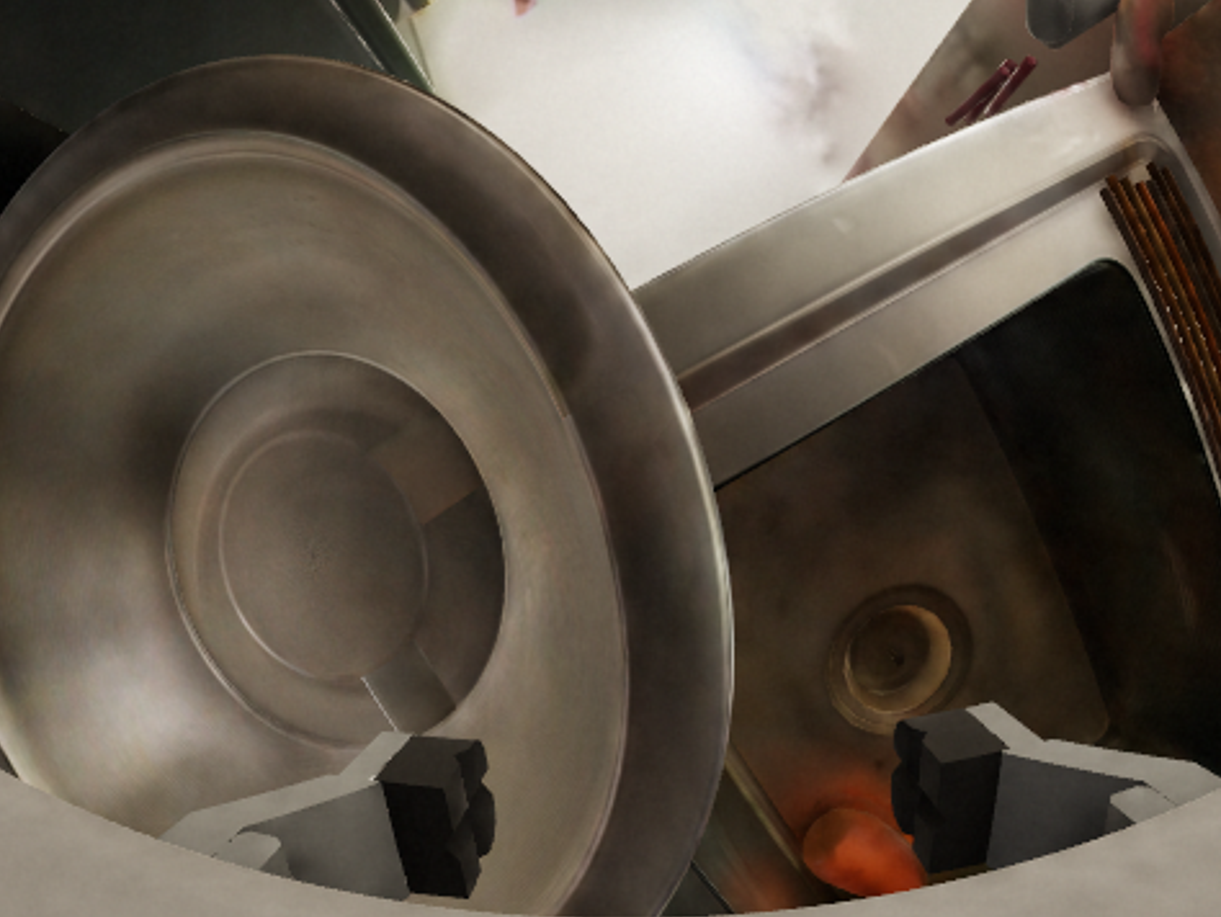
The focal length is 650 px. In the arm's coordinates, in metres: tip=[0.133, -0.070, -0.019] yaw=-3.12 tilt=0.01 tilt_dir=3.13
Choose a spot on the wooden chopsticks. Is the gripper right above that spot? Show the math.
Wooden chopsticks: at (1132, 240)
Where the gripper would land: (681, 671)
Offset right in the image ≈ 0.217 m
Offset up in the image ≈ 0.132 m
Image right, in the arm's axes = (cos(yaw), sin(yaw)) = (cos(-3.12), sin(-3.12)) = (-1.000, -0.022)
Image up, in the arm's axes = (-sin(yaw), cos(yaw)) = (0.022, -1.000)
Move = offset right * image right + offset up * image up = 0.217 * (-1.000, -0.022) + 0.132 * (0.022, -1.000) = (-0.214, -0.137) m
Target = tip + move = (0.133, -0.070) + (-0.214, -0.137) = (-0.081, -0.207) m
Distance to move = sqrt((-0.214)^2 + (-0.137)^2) = 0.254 m
Lined up (within 0.02 m)? 0.254 >= 0.02, so no
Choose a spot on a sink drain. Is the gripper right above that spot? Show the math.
Sink drain: at (884, 678)
Where the gripper would land: (681, 671)
Offset right in the image ≈ 0.159 m
Offset up in the image ≈ -0.140 m
Image right, in the arm's axes = (cos(yaw), sin(yaw)) = (cos(-3.12), sin(-3.12)) = (-1.000, -0.022)
Image up, in the arm's axes = (-sin(yaw), cos(yaw)) = (0.022, -1.000)
Move = offset right * image right + offset up * image up = 0.159 * (-1.000, -0.022) + (-0.140) * (0.022, -1.000) = (-0.162, 0.137) m
Target = tip + move = (0.133, -0.070) + (-0.162, 0.137) = (-0.029, 0.067) m
Distance to move = sqrt((-0.162)^2 + 0.137^2) = 0.212 m
Lined up (within 0.02 m)? 0.212 >= 0.02, so no
